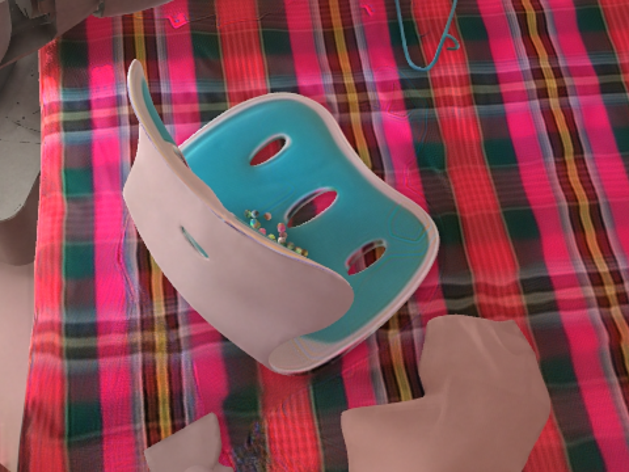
Operator: what's the real distance the point at (x=229, y=203) to the point at (x=299, y=167)
A. 7.4 inches
B. 4.2 inches
C. 2.4 inches
Robot: B.
Operator: Looking at this photo, what's the depth of the point at (x=391, y=456)?
A. 41.2 inches
B. 140.4 inches
C. 76.0 inches
Robot: A.
Operator: How far back from the lens is the point at (x=139, y=155)?
A. 41.4 inches
B. 58.0 inches
Robot: A.
Operator: Who's farther from the camera here, the point at (x=201, y=209) or the point at (x=299, y=167)?
A. the point at (x=201, y=209)
B. the point at (x=299, y=167)
Robot: B.
Operator: What's nearer the camera in this picture, the point at (x=266, y=255) or the point at (x=229, y=203)?
A. the point at (x=266, y=255)
B. the point at (x=229, y=203)
Robot: A.
Operator: Let me know the depth of the point at (x=248, y=293).
A. 73.5 inches
B. 38.3 inches
Robot: B.
